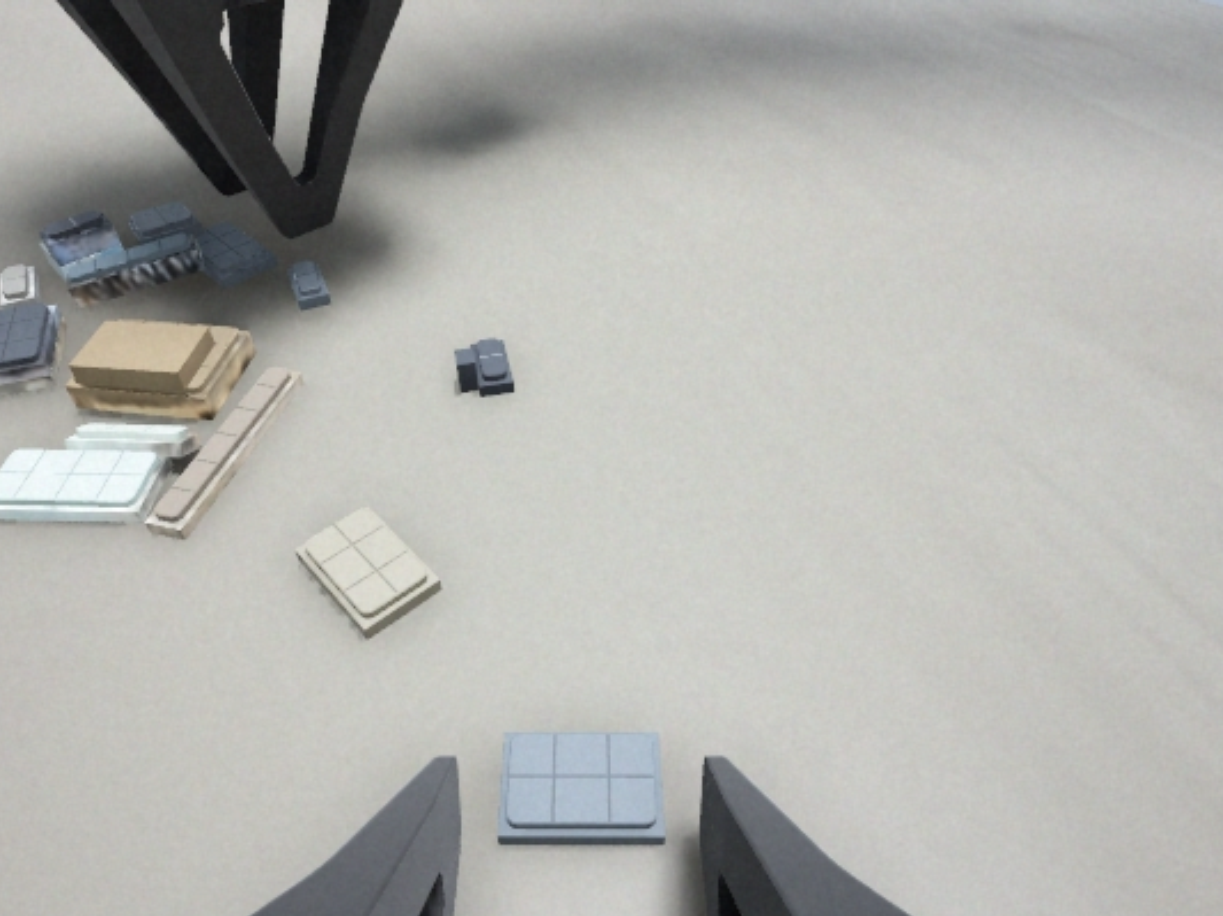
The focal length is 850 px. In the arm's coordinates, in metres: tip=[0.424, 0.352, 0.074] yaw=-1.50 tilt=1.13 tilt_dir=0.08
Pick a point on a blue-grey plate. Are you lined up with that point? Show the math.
Blue-grey plate: at (535, 788)
Where the gripper would land if it went straight down: (580, 814)
Offset right in the picture ≈ -0.006 m
Offset up in the picture ≈ 0.003 m
Picture right, in the arm's axes = (cos(yaw), sin(yaw)) = (cos(-1.50), sin(-1.50)) = (0.071, -0.997)
Picture up, in the arm's axes = (-sin(yaw), cos(yaw)) = (0.997, 0.071)
Move = offset right × picture right + offset up × picture up = -0.006 × (0.071, -0.997) + 0.003 × (0.997, 0.071) = (0.003, 0.006) m
Target = tip + move = (0.424, 0.352) + (0.003, 0.006) = (0.427, 0.358) m
Length of the move = √(0.003² + 0.006²) = 0.007 m
Lined up (within 0.02 m)? 0.007 < 0.02, so yes
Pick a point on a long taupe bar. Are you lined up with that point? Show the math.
Long taupe bar: at (221, 462)
Where the gripper would land if it went straight down: (580, 814)
Offset right in the picture ≈ -0.072 m
Offset up in the picture ≈ 0.070 m
Picture right, in the arm's axes = (cos(yaw), sin(yaw)) = (cos(-1.50), sin(-1.50)) = (0.071, -0.997)
Picture up, in the arm's axes = (-sin(yaw), cos(yaw)) = (0.997, 0.071)
Move = offset right × picture right + offset up × picture up = -0.072 × (0.071, -0.997) + 0.070 × (0.997, 0.071) = (0.065, 0.077) m
Target = tip + move = (0.424, 0.352) + (0.065, 0.077) = (0.489, 0.429) m
Length of the move = √(0.065² + 0.077²) = 0.101 m
Lined up (within 0.02 m)? 0.101 ≥ 0.02, so no
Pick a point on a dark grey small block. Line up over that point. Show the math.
Dark grey small block: at (480, 359)
Where the gripper would land if it went straight down: (580, 814)
Offset right in the picture ≈ -0.023 m
Offset up in the picture ≈ 0.102 m
Picture right, in the arm's axes = (cos(yaw), sin(yaw)) = (cos(-1.50), sin(-1.50)) = (0.071, -0.997)
Picture up, in the arm's axes = (-sin(yaw), cos(yaw)) = (0.997, 0.071)
Move = offset right × picture right + offset up × picture up = -0.023 × (0.071, -0.997) + 0.102 × (0.997, 0.071) = (0.100, 0.030) m
Target = tip + move = (0.424, 0.352) + (0.100, 0.030) = (0.524, 0.382) m
Length of the move = √(0.100² + 0.030²) = 0.104 m
Lined up to begin with (within 0.02 m)? 0.104 ≥ 0.02, so no
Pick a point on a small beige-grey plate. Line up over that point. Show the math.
Small beige-grey plate: at (379, 600)
Where the gripper would land if it went straight down: (580, 814)
Offset right in the picture ≈ -0.035 m
Offset up in the picture ≈ 0.037 m
Picture right, in the arm's axes = (cos(yaw), sin(yaw)) = (cos(-1.50), sin(-1.50)) = (0.071, -0.997)
Picture up, in the arm's axes = (-sin(yaw), cos(yaw)) = (0.997, 0.071)
Move = offset right × picture right + offset up × picture up = -0.035 × (0.071, -0.997) + 0.037 × (0.997, 0.071) = (0.034, 0.038) m
Target = tip + move = (0.424, 0.352) + (0.034, 0.038) = (0.458, 0.390) m
Length of the move = √(0.034² + 0.038²) = 0.051 m
Lined up to begin with (within 0.02 m)? 0.051 ≥ 0.02, so no
